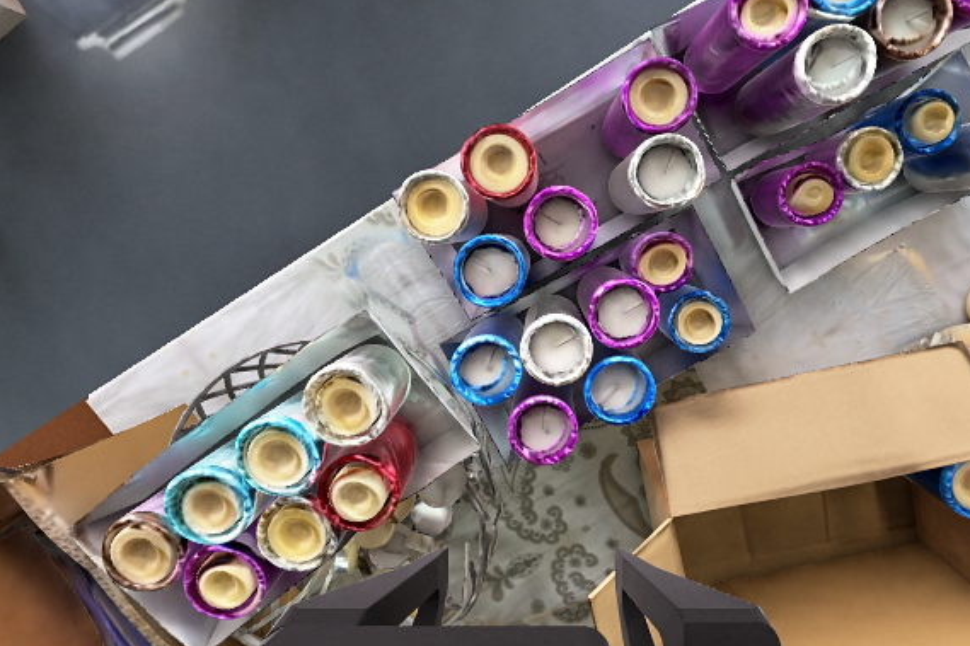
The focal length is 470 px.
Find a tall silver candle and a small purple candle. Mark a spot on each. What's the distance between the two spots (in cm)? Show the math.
Tall silver candle: pixel (832, 63), depth ≈ 32.0 cm
Small purple candle: pixel (791, 191), depth ≈ 37.5 cm
Offset in the image plane ≈ 7.7 cm
Depth offset = 37.5 - 32.0 = 5.5 cm
Total distance = √(offset in the image plane² + depth offset²) = √(7.7² + 5.5²) = 9.5 cm
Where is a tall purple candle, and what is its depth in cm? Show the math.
Pixel: (740, 48)
Edges: (721, 6), (770, 56)
Span in pixels = √((770 - 721)² + (56 - 6)²) = 70 px
Real span ≈ 4.8 cm
Depth = focal length · real span / span in pixels = 470 · 4.8 / 70 = 32.2 cm
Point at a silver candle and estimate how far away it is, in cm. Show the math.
Pixel: (681, 166)
Edges: (648, 138), (662, 211)
Span in pixels = √((662 - 648)² + (211 - 138)²) = 74 px
Real span ≈ 5.0 cm
Depth = focal length · real span / span in pixels = 470 · 5.0 / 74 = 31.8 cm
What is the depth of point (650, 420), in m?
0.355
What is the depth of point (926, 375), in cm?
34.7
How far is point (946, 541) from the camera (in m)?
0.415
